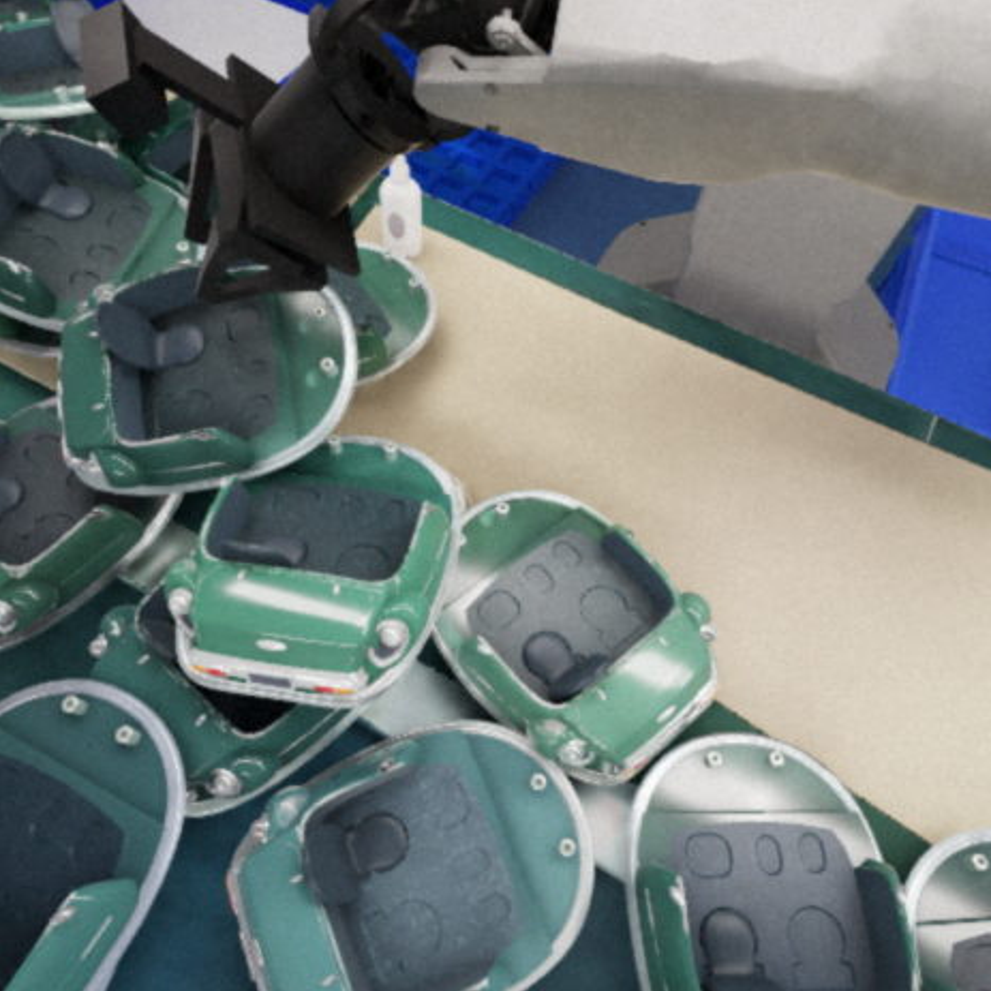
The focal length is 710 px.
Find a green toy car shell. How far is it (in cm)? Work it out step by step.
Location: (262, 379)
Edges: (55, 386), (357, 362)
Apparent size = sqrt((357 - 55)**2 + (386 - 362)**2) = 303 px
Physical size ~ 18.1 cm
Depth = focal length * physical size / apparent size = 710 * 18.1 / 303 = 42.4 cm
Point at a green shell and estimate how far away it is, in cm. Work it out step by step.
Location: (358, 959)
Edges: (248, 965), (582, 805)
Apparent size = sqrt((582 - 248)**2 + (965 - 805)**2) = 370 px
Physical size ~ 18.8 cm
Depth = focal length * physical size / apparent size = 710 * 18.8 / 370 = 36.1 cm
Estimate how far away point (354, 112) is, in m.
0.319
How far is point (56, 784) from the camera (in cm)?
35.7
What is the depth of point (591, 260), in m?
1.666
